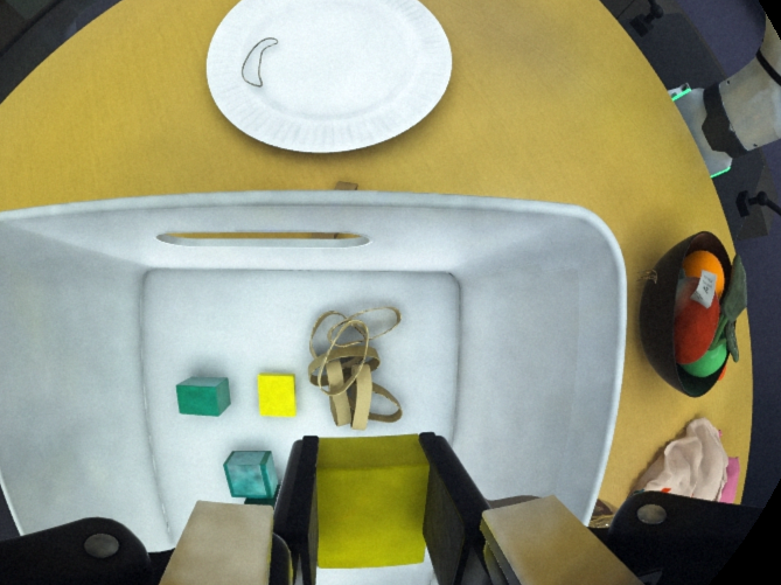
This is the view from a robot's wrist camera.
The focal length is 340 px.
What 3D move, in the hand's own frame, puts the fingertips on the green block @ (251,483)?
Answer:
Head 76mm left, 106mm down and 146mm forward.
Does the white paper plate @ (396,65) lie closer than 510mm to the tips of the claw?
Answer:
yes
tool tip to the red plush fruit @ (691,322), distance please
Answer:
My estimate: 301mm.
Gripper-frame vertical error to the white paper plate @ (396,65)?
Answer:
Shift 246mm up.
